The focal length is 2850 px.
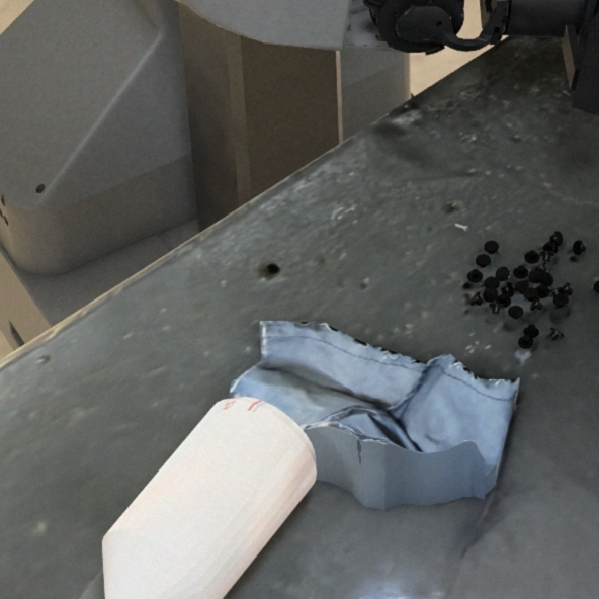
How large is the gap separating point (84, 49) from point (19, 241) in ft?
0.702

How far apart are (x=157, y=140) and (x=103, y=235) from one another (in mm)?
123

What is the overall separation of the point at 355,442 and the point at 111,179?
1.097 meters

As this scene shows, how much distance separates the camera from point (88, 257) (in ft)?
9.985

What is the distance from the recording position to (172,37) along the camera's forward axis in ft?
9.680

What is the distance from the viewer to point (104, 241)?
303.9 centimetres

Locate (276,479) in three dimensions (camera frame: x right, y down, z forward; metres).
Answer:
(-0.015, 0.120, 1.904)

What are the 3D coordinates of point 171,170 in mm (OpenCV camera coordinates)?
(-135, -136, 3016)

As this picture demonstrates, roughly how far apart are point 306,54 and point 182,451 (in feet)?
3.012

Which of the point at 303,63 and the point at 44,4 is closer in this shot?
the point at 303,63

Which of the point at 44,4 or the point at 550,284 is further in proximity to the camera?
the point at 44,4

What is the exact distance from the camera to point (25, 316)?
3.088 meters

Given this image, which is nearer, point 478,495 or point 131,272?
point 478,495

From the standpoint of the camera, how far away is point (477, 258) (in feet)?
6.917

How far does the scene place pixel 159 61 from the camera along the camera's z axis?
295.4 centimetres

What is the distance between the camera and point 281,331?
205.6 cm

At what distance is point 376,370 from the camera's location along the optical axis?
2.033 metres
